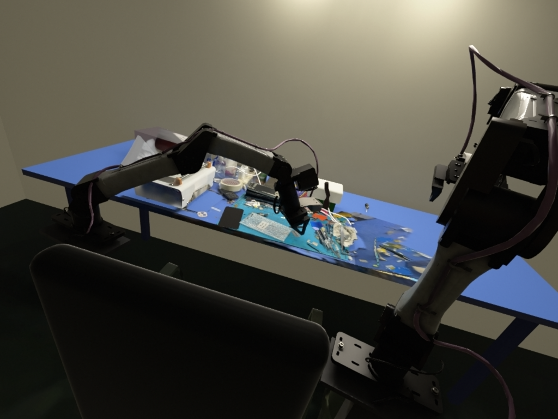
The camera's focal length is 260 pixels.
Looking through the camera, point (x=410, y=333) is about forty-two centimetres away.
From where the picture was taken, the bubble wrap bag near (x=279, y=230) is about ninety-one centimetres away.
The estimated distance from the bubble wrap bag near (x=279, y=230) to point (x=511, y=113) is sixty-seven centimetres.
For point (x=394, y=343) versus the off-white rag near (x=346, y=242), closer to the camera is point (x=394, y=343).
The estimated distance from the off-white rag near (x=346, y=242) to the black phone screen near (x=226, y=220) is forty-three centimetres.
